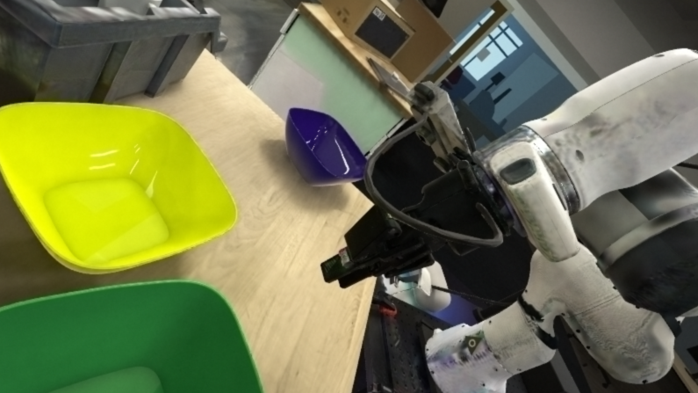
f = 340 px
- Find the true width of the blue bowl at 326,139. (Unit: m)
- about 0.197 meters
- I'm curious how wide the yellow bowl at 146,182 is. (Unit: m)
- about 0.196 meters
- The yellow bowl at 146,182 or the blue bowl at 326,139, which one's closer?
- the yellow bowl
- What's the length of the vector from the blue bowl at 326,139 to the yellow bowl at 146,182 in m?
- about 0.460 meters
